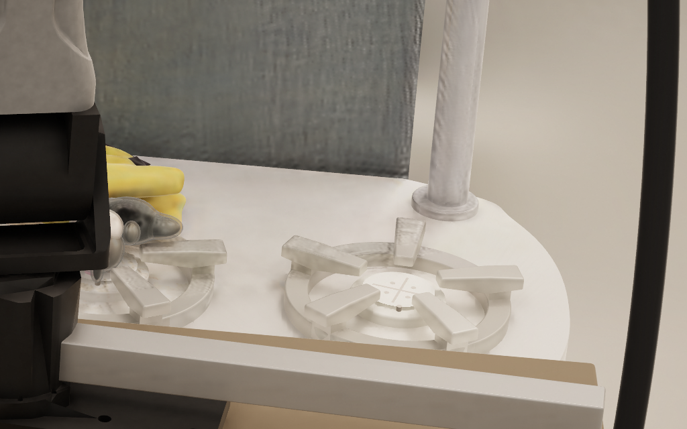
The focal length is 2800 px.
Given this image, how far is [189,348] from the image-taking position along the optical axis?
1.233 m

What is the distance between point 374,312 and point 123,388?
351 millimetres

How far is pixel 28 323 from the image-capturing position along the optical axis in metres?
1.214

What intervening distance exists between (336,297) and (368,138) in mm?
210

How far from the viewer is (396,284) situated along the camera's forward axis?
1593 mm

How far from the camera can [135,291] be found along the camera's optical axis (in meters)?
1.534

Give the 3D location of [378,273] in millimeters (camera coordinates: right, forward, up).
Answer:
(20, 1603, -34)

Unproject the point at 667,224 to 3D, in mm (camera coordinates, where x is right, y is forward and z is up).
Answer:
(122, 1055, -4)

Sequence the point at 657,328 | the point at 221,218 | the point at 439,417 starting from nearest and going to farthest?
the point at 657,328 < the point at 439,417 < the point at 221,218

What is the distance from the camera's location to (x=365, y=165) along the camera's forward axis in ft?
5.728

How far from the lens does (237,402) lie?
123.3cm

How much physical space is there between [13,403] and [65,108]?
134 mm

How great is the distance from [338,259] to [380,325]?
4.9 centimetres

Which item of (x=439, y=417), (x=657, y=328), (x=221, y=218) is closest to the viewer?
(x=657, y=328)

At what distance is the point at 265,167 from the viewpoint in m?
1.746

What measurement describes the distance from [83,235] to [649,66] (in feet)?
1.022

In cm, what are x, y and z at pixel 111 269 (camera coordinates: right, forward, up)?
(-12.9, 155.8, -3.0)

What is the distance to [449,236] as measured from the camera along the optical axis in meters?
1.684

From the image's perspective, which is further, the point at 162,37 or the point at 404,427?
the point at 162,37

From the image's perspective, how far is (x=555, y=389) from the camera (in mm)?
1223

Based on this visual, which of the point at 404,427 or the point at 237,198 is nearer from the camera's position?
the point at 404,427

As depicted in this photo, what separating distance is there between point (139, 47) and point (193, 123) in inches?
2.37

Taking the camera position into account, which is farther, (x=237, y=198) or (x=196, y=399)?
(x=237, y=198)
